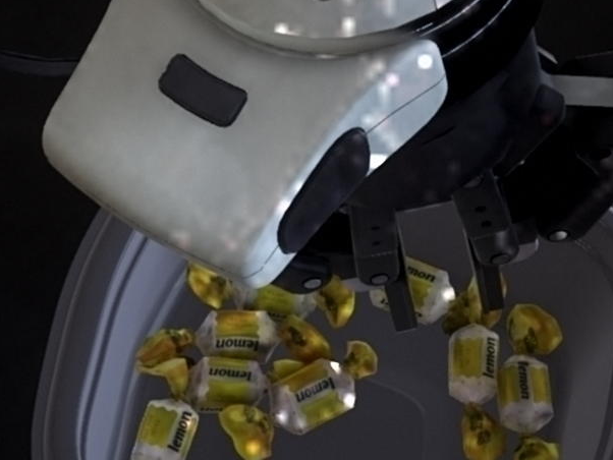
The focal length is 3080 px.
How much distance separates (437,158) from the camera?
2.452 feet

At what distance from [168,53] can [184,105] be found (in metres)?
0.014

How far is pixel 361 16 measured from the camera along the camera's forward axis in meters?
0.671

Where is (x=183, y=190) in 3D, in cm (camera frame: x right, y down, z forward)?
(-2.8, -0.9, 69.0)

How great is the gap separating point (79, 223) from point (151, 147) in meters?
0.267

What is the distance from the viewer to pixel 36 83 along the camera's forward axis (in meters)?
0.983

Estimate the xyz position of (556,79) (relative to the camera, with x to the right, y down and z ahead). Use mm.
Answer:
(65, -39, 803)

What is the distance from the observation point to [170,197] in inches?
27.22

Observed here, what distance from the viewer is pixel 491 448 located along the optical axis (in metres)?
0.928

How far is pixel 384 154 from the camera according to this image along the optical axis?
0.708 m

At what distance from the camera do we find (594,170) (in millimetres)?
816

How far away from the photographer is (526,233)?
2.804 ft
